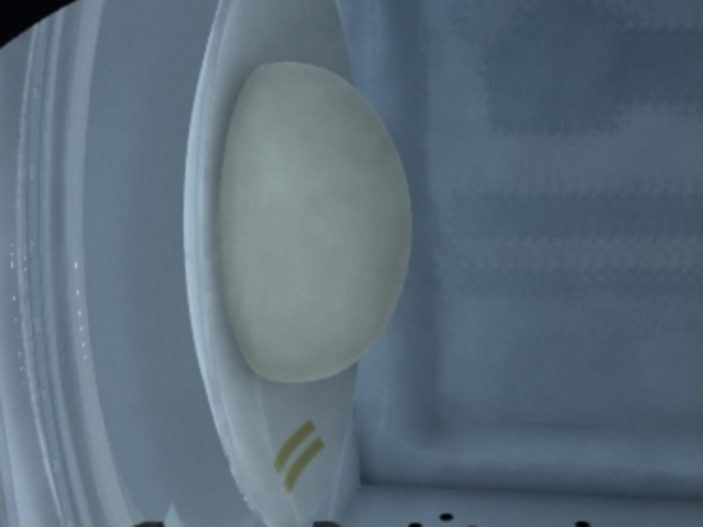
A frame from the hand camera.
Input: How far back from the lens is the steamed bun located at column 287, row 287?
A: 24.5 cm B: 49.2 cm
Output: A
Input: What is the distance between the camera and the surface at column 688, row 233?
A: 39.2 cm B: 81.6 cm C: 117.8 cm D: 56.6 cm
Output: A
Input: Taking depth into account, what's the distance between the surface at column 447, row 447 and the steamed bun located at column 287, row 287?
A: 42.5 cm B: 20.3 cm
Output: B
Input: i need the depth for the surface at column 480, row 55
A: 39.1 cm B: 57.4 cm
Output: A
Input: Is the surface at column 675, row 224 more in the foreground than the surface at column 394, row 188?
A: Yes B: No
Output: B
